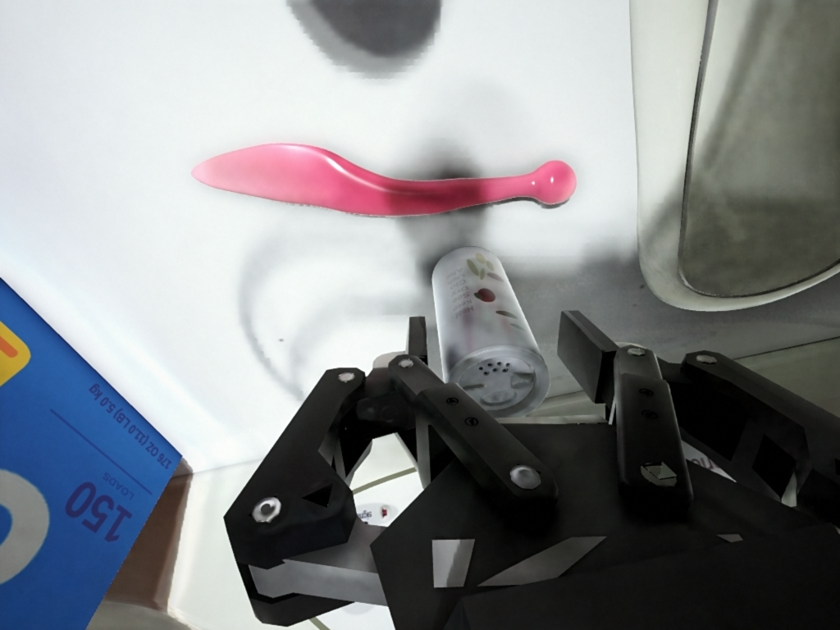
Is the gripper going to be short of the pink utensil at (228, 172) even after moving 2 cm in the direction it points?
Options: Yes | No
Answer: Yes
How far should the end effector advance along its axis to be level with the spot at pixel (352, 114)?
Options: 9 cm | 4 cm | 2 cm
Answer: 4 cm
how should u move the fingers to reach the spot at pixel (150, 433) (side, height, depth)
Options: 22 cm left, then 12 cm up, then 8 cm forward | 22 cm left, then 12 cm down, then 8 cm forward | 22 cm right, then 12 cm up, then 8 cm forward | 22 cm right, then 12 cm down, then 8 cm forward
Answer: 22 cm left, then 12 cm down, then 8 cm forward
